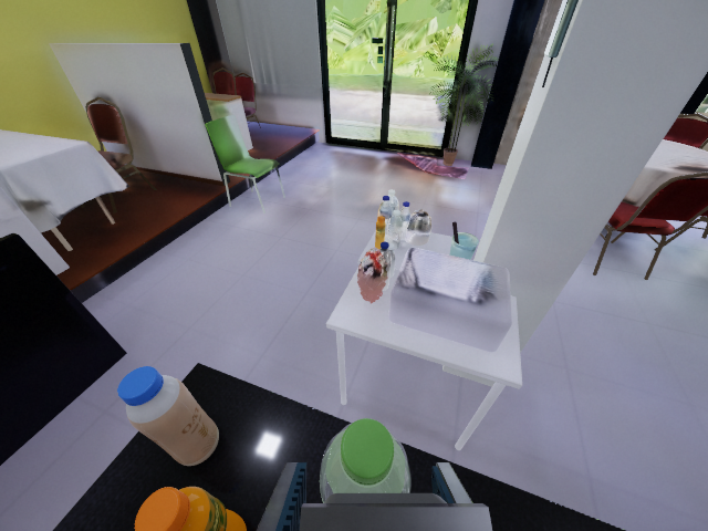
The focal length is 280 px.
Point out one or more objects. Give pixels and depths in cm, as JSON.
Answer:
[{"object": "beige milk bottle", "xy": [181, 429], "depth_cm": 29.7}]

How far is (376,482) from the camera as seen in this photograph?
15.7 centimetres

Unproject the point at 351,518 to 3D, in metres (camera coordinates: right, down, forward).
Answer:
(0.000, 0.036, 0.040)

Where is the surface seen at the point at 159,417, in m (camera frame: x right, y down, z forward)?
(-0.185, 0.145, 0.271)

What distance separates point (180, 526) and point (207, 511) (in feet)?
0.083

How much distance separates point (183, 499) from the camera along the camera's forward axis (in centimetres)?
20.3

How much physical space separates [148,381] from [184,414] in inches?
2.27

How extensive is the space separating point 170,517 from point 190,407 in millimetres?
125

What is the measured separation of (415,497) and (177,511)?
0.231 m

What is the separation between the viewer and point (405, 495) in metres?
0.054

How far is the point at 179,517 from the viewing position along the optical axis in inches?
7.72

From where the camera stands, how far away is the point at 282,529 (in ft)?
0.290

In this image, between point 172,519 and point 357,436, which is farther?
point 172,519

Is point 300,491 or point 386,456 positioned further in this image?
point 386,456

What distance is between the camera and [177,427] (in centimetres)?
29.1

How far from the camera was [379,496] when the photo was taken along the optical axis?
0.053 metres

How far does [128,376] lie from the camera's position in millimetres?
266
